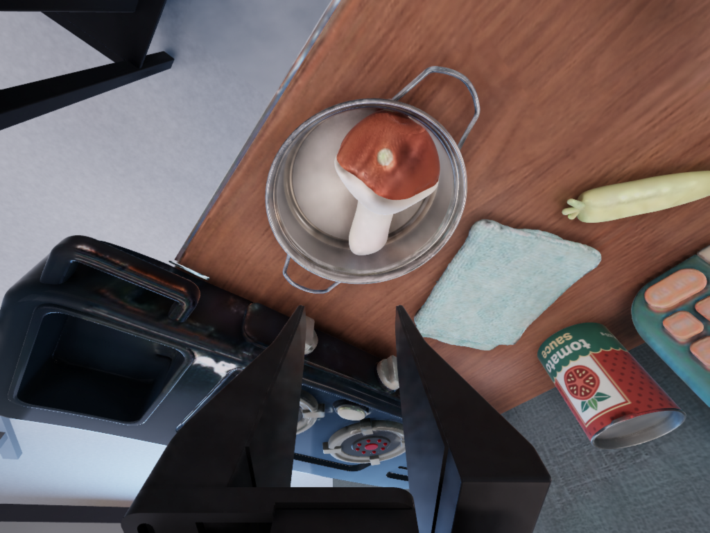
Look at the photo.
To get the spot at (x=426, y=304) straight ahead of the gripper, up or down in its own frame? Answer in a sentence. In the gripper's frame, pointing straight at the spot at (x=426, y=304) requires the gripper to move down.
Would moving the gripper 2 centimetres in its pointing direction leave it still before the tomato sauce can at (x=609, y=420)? yes
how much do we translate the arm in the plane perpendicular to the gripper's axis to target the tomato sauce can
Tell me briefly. Roughly 19.0 centimetres right and 11.7 centimetres down.
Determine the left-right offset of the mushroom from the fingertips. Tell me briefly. Maybe 1.7 centimetres right.
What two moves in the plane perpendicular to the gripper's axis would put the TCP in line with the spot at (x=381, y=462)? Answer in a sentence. The offset is 3.0 centimetres right and 24.5 centimetres down.
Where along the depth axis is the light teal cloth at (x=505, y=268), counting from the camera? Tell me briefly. Estimated at 21.7 centimetres.
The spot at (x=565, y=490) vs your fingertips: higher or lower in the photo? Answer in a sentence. The spot at (x=565, y=490) is lower in the photo.
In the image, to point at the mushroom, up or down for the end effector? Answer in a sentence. The gripper should go up.
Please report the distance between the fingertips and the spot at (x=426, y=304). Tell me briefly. Estimated at 11.3 centimetres.
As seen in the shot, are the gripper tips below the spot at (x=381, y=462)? No.
